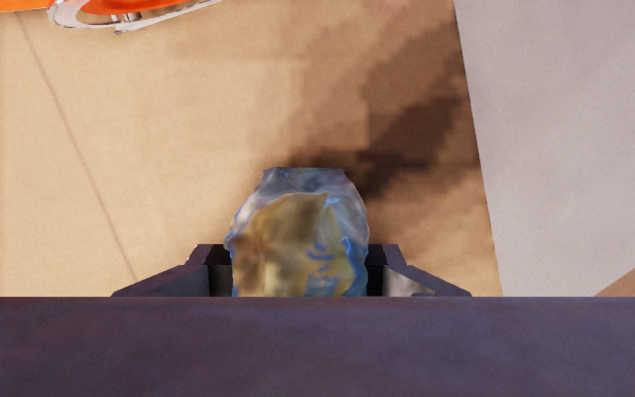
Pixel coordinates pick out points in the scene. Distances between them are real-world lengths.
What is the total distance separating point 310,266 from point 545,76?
216mm

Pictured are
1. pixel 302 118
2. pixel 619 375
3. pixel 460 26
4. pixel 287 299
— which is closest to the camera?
pixel 619 375

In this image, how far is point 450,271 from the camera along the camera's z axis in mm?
158

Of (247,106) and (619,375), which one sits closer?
(619,375)

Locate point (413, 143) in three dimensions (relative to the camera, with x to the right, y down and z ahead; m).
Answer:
(0.030, -0.017, 0.145)

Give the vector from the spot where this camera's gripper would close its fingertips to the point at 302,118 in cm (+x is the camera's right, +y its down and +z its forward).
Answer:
(0.1, -4.5, 0.2)

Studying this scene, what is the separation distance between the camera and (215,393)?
6.2 centimetres

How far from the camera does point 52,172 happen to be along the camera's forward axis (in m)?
0.15

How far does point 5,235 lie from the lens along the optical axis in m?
0.15

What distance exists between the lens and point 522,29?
0.831 feet

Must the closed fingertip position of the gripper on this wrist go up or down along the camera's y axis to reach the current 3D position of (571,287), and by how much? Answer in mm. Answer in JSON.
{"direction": "down", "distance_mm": 38}

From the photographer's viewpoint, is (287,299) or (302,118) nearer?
(287,299)

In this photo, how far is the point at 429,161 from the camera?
14.6 cm

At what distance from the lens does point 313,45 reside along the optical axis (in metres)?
0.14

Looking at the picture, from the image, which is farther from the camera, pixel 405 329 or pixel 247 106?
pixel 247 106

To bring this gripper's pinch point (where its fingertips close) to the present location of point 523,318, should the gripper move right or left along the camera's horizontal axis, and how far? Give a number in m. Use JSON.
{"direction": "right", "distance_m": 0.041}

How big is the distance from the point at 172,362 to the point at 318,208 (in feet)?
0.20

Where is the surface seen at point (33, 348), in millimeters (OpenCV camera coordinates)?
(-44, 23, 71)

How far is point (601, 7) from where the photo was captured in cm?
25.0

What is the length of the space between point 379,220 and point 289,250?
0.05m

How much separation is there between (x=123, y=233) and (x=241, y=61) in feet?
0.23

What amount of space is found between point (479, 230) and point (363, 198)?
0.04m

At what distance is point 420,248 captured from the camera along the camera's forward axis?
0.15 meters

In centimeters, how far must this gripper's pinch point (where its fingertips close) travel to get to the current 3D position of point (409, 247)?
4.0

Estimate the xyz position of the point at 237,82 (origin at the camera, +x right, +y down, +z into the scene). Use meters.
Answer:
(-0.024, -0.035, 0.140)

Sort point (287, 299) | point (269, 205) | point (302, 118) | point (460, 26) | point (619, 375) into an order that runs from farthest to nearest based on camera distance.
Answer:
point (460, 26)
point (302, 118)
point (269, 205)
point (287, 299)
point (619, 375)
